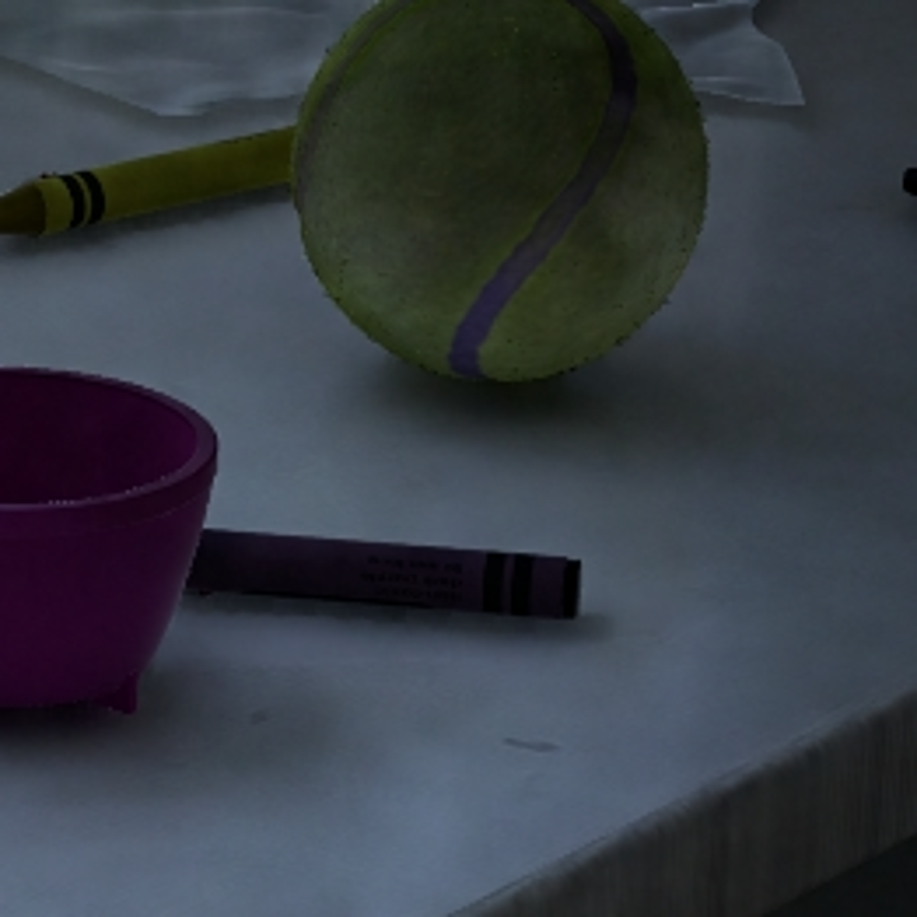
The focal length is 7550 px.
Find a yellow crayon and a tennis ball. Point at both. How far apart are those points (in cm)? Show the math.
Yellow crayon: pixel (61, 208), depth ≈ 123.7 cm
Tennis ball: pixel (432, 148), depth ≈ 113.9 cm
Difference in the image plane ≈ 5.3 cm
Depth difference = 123.7 - 113.9 = 9.8 cm
Total distance = sqrt(difference in the image plane^2 + depth difference^2) = sqrt(5.3^2 + 9.8^2) = 11.1 cm
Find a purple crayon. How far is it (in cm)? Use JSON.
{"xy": [372, 579], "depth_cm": 108.0}
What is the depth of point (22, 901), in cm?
98.5
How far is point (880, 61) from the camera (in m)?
1.340
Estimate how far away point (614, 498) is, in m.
1.129
